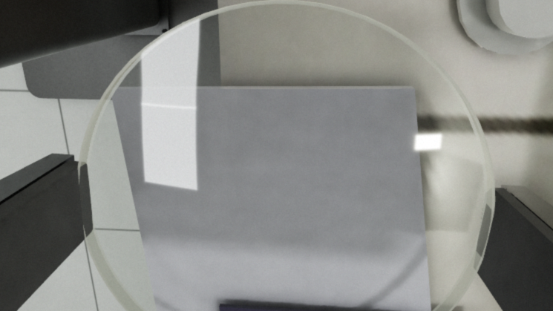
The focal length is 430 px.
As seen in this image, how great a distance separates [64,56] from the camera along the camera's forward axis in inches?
36.70

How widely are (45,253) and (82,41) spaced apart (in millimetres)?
585

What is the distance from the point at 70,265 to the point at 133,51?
657 mm

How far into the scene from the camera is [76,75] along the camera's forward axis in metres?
0.947

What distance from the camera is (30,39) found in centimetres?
46.3

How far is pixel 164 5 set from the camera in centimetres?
86.9

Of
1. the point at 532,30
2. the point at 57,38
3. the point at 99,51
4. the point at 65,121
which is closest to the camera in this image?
the point at 532,30

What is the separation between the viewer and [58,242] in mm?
69

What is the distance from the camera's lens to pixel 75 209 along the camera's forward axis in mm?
74

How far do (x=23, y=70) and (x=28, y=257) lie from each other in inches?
41.43

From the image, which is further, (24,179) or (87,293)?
(87,293)

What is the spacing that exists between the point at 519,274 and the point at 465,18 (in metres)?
0.041

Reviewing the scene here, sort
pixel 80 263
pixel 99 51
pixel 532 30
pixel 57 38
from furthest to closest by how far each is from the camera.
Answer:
pixel 80 263
pixel 99 51
pixel 57 38
pixel 532 30

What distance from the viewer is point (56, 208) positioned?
68 millimetres

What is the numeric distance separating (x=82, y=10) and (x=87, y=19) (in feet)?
0.048

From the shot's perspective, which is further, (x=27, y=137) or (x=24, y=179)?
(x=27, y=137)

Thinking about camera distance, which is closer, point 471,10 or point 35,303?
point 471,10

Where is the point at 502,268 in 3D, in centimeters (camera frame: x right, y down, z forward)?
(3.6, 1.8, 6.8)

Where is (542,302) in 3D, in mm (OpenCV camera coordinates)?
(36, 20, 57)

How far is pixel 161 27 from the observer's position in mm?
886

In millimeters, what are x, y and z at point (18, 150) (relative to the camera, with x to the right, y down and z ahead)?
(-646, -13, 1073)

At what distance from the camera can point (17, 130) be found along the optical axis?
1.053 meters
